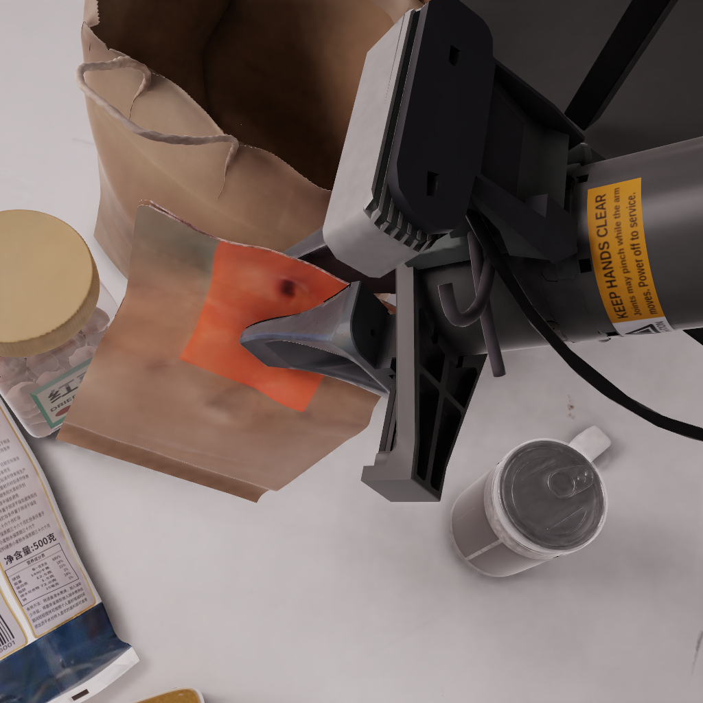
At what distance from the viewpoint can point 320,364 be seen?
0.318 metres

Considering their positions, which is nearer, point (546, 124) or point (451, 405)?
point (546, 124)

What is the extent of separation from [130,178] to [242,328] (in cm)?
19.3

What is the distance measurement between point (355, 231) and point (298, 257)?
13.2cm

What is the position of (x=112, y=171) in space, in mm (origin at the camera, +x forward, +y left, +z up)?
(491, 150, 113)

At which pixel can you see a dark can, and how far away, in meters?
(550, 515), 0.505 meters

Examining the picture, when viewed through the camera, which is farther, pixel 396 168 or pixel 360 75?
pixel 360 75

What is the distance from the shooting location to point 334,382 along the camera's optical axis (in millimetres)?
348

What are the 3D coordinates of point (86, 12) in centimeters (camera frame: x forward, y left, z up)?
(43.5, 14.7, 18.8)

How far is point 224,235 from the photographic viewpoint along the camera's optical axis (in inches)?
18.17

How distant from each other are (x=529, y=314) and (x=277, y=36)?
0.432 m

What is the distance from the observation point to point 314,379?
348 mm

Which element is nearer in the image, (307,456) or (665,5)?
(307,456)

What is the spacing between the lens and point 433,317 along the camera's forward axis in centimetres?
26.4

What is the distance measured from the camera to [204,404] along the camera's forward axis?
357 mm

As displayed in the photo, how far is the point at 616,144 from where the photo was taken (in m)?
0.887

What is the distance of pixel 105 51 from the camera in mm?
426

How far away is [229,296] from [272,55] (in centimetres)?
34.1
